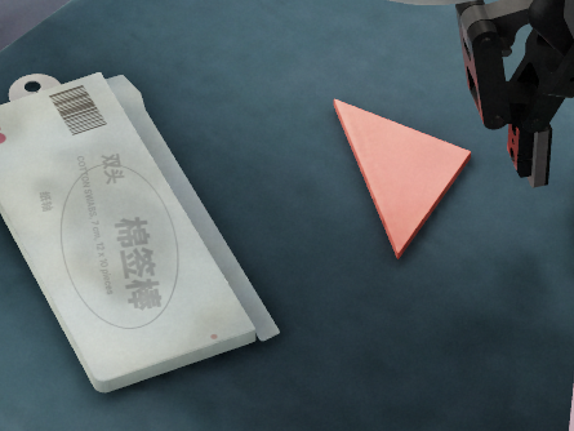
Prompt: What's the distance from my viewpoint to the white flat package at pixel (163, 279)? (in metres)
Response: 1.26

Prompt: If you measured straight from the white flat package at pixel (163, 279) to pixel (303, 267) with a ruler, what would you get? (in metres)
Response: 0.06

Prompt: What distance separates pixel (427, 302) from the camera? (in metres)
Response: 1.27

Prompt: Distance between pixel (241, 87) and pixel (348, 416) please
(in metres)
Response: 0.20

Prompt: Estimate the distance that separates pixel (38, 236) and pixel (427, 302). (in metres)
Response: 0.18

